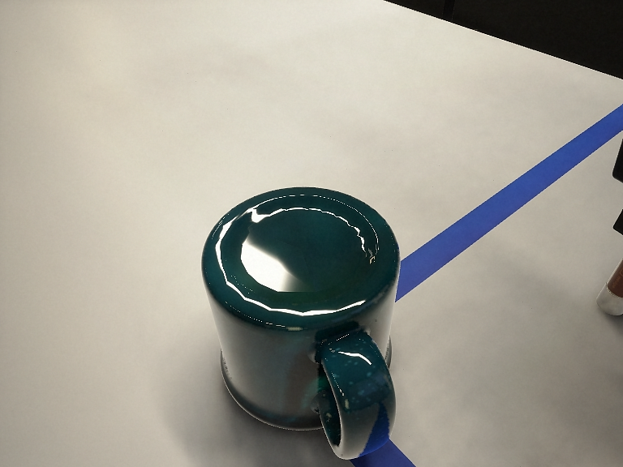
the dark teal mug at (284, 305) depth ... 20.5 centimetres
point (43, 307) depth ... 32.5 centimetres
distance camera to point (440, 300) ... 32.0 centimetres
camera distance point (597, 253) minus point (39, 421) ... 8.0 centimetres
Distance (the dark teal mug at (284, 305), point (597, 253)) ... 26.3 centimetres
